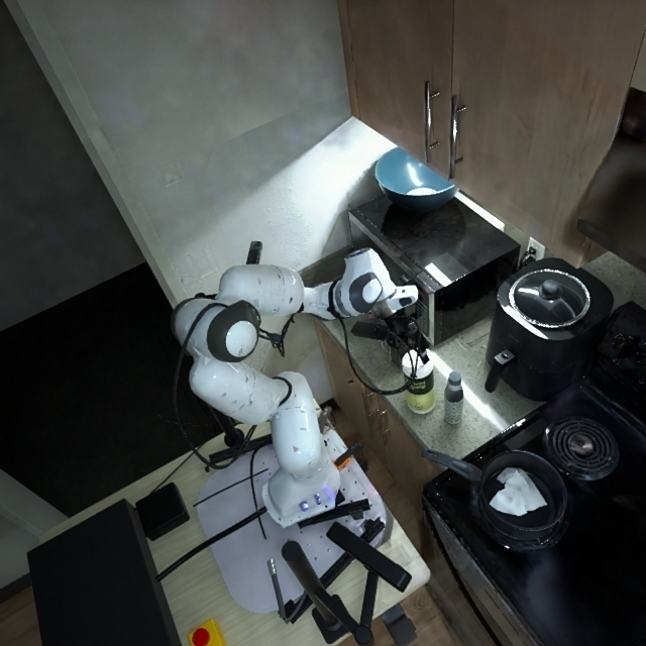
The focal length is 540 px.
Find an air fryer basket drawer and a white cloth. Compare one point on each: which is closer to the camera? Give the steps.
Air fryer basket drawer: pixel (528, 384), depth: about 150.4 cm
White cloth: pixel (512, 497), depth: about 131.8 cm
Compare the depths: 131.8 < 150.4
Closer: white cloth
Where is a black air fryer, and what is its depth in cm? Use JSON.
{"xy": [523, 341], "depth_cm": 142.1}
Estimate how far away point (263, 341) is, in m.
2.08
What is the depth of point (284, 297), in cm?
110.1
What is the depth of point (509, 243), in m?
1.60
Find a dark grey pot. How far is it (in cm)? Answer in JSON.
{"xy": [543, 516], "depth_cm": 128.9}
